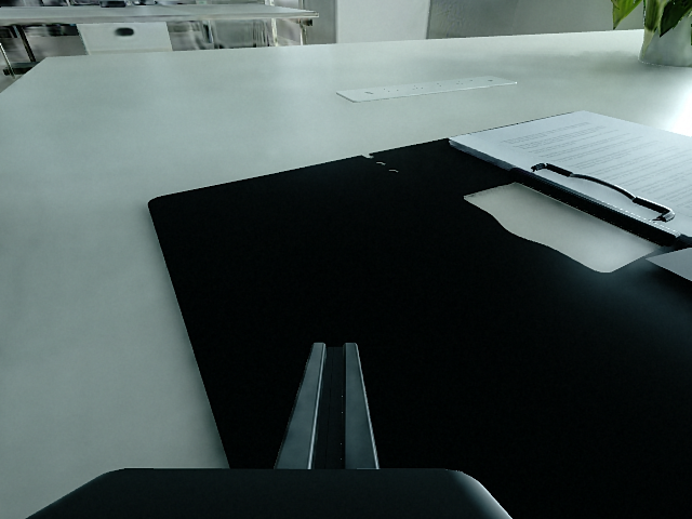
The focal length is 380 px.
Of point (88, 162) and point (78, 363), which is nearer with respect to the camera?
point (78, 363)

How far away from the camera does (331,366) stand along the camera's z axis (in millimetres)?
103

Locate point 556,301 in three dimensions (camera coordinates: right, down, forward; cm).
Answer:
(10.2, 2.0, 18.6)

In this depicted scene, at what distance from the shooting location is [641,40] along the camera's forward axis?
1141 millimetres

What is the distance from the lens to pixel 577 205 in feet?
0.874

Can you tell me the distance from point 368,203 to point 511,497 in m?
0.195

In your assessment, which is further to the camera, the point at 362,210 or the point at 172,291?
the point at 362,210

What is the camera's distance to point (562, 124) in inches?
15.95

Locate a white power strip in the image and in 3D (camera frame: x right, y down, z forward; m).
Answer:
[480,83], at (0.215, -0.281, 0.612)

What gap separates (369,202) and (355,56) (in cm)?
73.0

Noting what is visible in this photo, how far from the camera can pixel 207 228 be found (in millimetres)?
243

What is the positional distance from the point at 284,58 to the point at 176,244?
75.3 centimetres

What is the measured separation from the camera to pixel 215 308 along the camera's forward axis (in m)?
0.182

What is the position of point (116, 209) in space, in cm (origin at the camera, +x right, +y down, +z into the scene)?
(-16.3, -3.6, 27.1)

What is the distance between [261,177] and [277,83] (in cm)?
38.8

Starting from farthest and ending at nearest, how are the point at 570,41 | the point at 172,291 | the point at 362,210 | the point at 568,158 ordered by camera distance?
the point at 570,41, the point at 568,158, the point at 362,210, the point at 172,291

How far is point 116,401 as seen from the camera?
0.476 ft

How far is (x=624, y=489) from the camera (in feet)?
0.379
